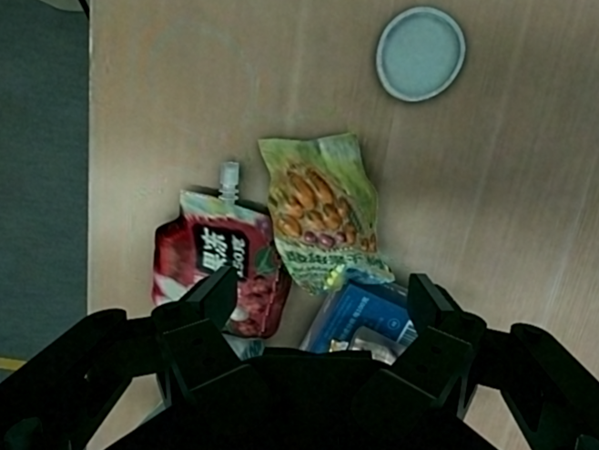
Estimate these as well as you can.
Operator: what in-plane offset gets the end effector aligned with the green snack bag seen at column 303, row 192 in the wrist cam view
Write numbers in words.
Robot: Two centimetres left, three centimetres up
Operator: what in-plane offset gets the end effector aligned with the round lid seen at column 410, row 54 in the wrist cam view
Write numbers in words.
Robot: Seven centimetres right, fifteen centimetres up
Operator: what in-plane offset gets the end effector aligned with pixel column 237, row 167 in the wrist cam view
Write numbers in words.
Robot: Eight centimetres left, five centimetres up
